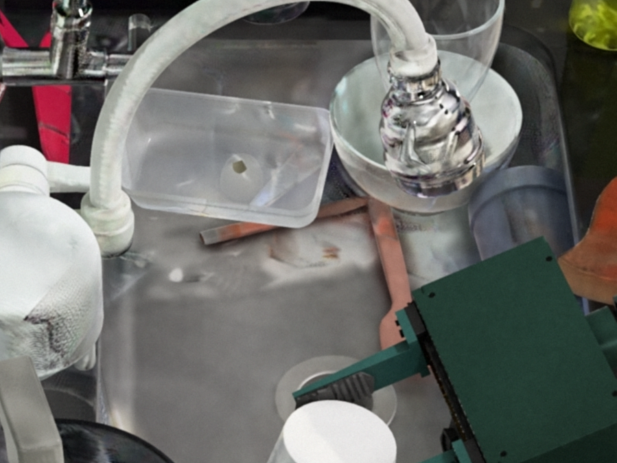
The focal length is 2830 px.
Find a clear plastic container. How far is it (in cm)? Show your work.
Location: (196, 177)
Endpoints: (219, 217), (235, 97)
Apparent span = √((235 − 219)² + (217 − 97)²) = 121 px
Actual span ≈ 9.0 cm
Depth = focal length × actual span / apparent span = 2830 × 9.0 / 121 = 210.5 cm
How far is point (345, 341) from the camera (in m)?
2.018
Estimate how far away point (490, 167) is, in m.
2.036
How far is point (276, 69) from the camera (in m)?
2.137
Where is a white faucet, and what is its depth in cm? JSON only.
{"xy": [417, 132], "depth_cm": 156.6}
